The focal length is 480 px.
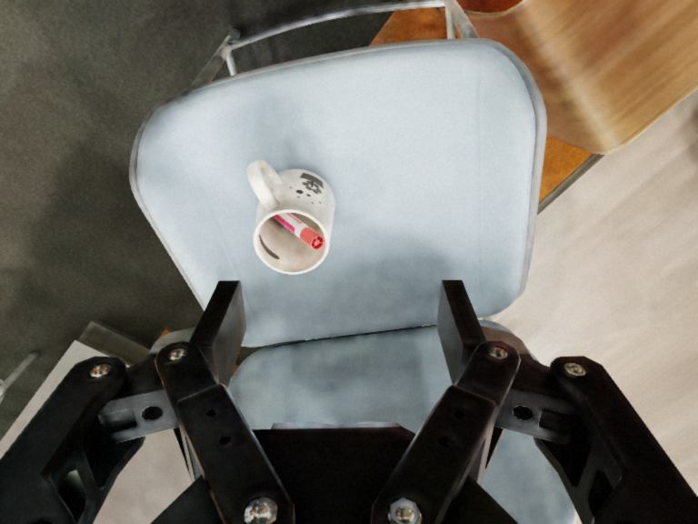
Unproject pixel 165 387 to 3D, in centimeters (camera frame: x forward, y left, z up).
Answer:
(11.8, 4.5, -3.1)

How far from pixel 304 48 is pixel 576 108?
61.5 centimetres

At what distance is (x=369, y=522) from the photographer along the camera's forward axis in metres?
0.09

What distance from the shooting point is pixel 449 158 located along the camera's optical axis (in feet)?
1.91

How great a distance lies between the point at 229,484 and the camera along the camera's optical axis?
8.9cm

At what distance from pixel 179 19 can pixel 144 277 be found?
2.464 feet

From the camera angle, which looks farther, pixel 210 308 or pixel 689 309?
pixel 689 309

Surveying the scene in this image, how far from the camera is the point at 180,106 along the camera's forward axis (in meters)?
0.56

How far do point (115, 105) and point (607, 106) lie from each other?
3.528ft

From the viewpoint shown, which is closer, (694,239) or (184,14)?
(184,14)

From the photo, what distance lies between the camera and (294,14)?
1048 millimetres

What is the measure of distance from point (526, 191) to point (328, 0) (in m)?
0.72

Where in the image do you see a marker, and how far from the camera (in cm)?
(287,216), 57.4 cm

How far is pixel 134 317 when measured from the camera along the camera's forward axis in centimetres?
154.3

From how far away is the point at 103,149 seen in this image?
123.1 cm

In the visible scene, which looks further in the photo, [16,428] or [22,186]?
[22,186]

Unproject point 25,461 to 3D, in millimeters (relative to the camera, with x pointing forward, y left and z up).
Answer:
(98, 67, -41)

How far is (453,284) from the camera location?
0.540ft
